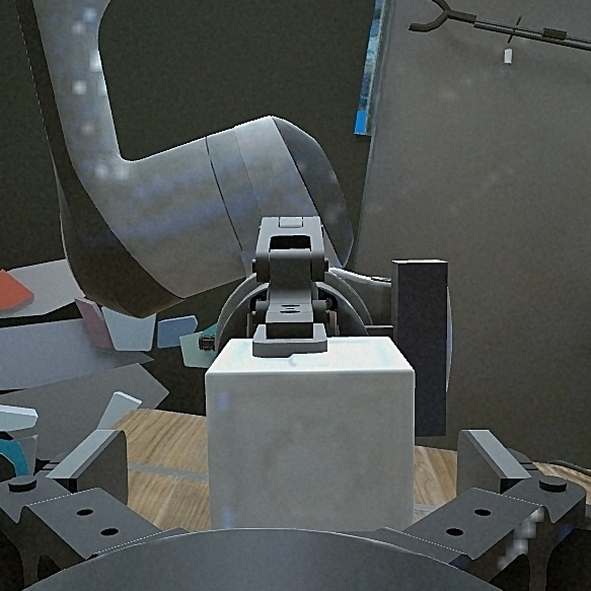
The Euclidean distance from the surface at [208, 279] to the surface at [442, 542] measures 355mm.
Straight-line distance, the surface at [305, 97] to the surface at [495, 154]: 589mm.
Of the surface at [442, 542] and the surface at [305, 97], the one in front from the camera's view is the surface at [442, 542].
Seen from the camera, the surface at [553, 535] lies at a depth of 110mm.
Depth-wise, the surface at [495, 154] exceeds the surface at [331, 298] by 1695mm.
